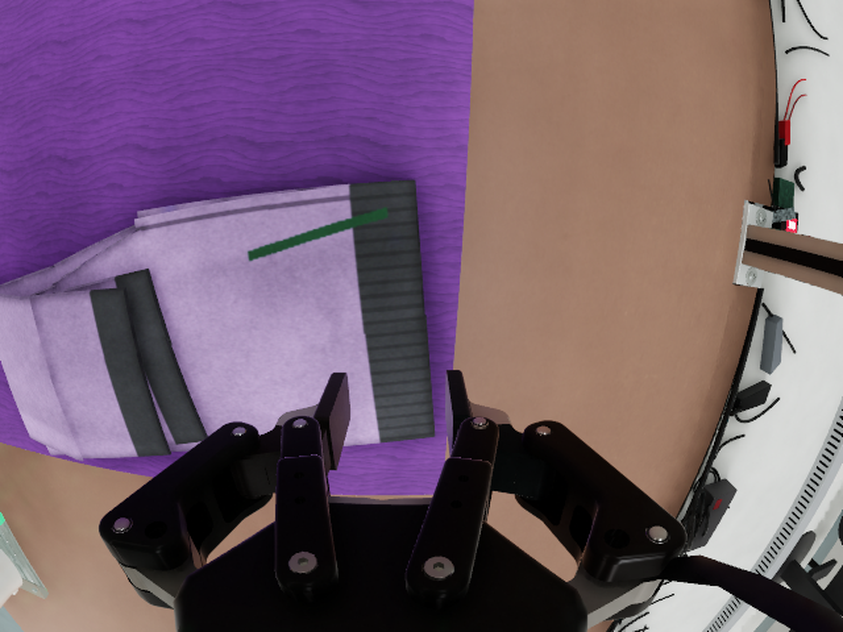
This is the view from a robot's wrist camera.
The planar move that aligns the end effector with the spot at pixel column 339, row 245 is 1.2 inches to the left and 2.1 inches up.
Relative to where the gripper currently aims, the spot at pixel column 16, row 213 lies 10.1 inches to the left and 3.6 inches up.
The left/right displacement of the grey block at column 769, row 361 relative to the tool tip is 16.1 inches to the right.
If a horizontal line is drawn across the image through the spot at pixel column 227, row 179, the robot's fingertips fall below it.
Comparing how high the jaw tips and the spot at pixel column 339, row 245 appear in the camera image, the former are lower.
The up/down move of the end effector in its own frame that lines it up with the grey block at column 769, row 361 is 3.1 inches down.
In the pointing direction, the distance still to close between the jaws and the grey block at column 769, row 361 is 6.7 inches.
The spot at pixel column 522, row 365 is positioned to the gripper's right.
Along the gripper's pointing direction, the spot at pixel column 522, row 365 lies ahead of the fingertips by 5.8 inches.
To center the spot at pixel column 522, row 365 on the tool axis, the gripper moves 3.6 inches to the right and 2.3 inches down.
